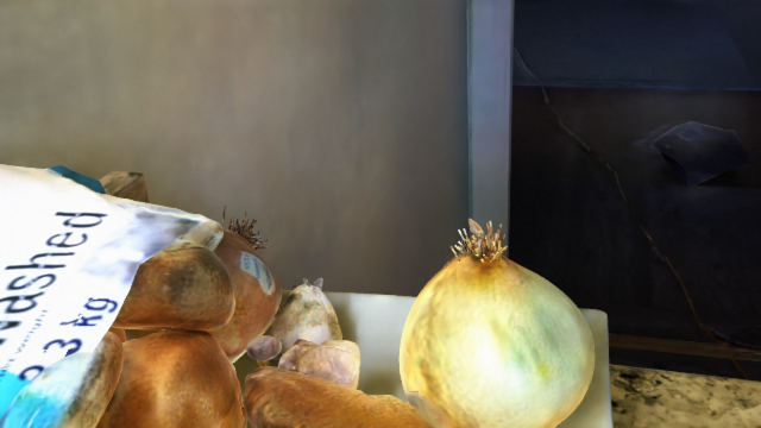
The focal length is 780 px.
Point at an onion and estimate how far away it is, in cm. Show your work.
Position in the image: (529, 332)
Edge pixels: (427, 283), (557, 424)
Size in pixels = sqrt((557 - 427)^2 + (424 - 283)^2) = 192 px
Actual size ≈ 8.0 cm
Distance = focal length * actual size / size in pixels = 780 * 8.0 / 192 = 32.5 cm
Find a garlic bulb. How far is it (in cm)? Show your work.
Position in the image: (328, 357)
Edge pixels: (290, 347), (358, 367)
Size in pixels = sqrt((358 - 290)^2 + (367 - 347)^2) = 71 px
Actual size ≈ 3.4 cm
Distance = focal length * actual size / size in pixels = 780 * 3.4 / 71 = 37.4 cm
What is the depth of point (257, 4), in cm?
65.3
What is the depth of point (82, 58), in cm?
43.9
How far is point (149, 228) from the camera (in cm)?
31.0
